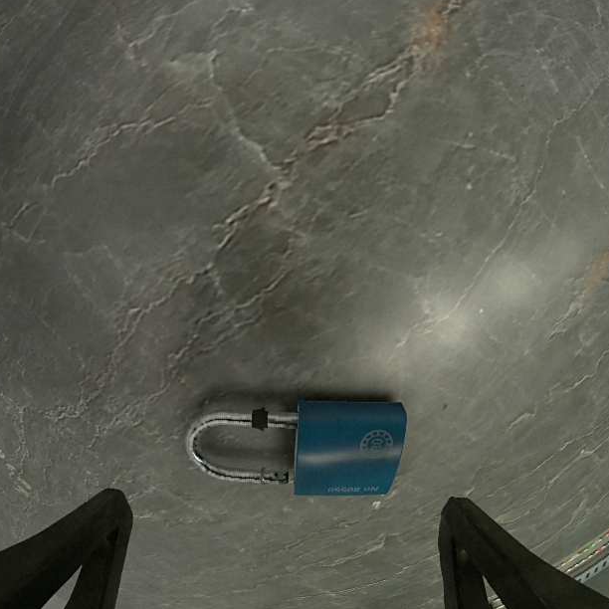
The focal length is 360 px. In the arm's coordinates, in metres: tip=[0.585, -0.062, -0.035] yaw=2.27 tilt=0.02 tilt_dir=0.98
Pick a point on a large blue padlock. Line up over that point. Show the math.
Large blue padlock: at (342, 447)
Spot straight below the gripper: (286, 437)
Gap right in the image ≈ 0.018 m
Gap up in the image ≈ 0.010 m (measured in the arm's xy plane; from this camera angle, the point appears below the landing spot)
Image right, in the arm's axes = (cos(yaw), sin(yaw)) = (cos(2.27), sin(2.27)) = (-0.644, 0.765)
Image up, in the arm's axes = (-sin(yaw), cos(yaw)) = (-0.765, -0.644)
Move = gap right · image right + gap up · image up = 0.018 · (-0.644, 0.765) + 0.010 · (-0.765, -0.644) = (-0.019, 0.007) m
Goal = tip + move = (0.585, -0.062) + (-0.019, 0.007) = (0.566, -0.055) m
Length of the move = √((-0.019)² + 0.007²) = 0.02025 m
Lined up to begin with (within 0.02 m)? 0.02025 ≥ 0.02, so no
